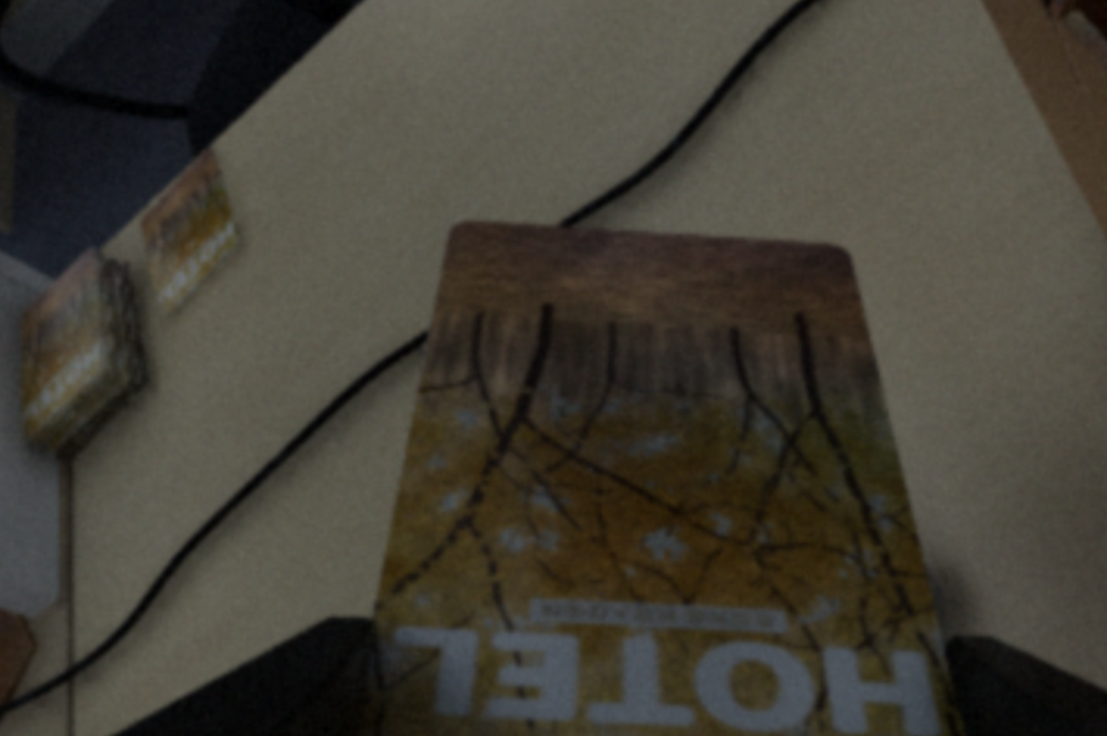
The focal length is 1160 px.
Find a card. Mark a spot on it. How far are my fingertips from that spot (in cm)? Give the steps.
Where the fingertips would meet: at (647, 680), depth: about 11.0 cm
Card: at (721, 416), depth: about 13.2 cm
Forward = object depth - fingertip depth = 13.2 - 11.0 = 2.2 cm
Right of the fingertips: about 0.9 cm
Down from the fingertips: about -2.5 cm
Straight-line distance = sqrt(forward^2 + right^2 + down^2) = sqrt(2.2^2 + 0.9^2 + (-2.5)^2) = 3.4 cm
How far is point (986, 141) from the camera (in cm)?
30.5
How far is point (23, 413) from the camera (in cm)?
51.7
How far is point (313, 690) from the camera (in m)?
0.09
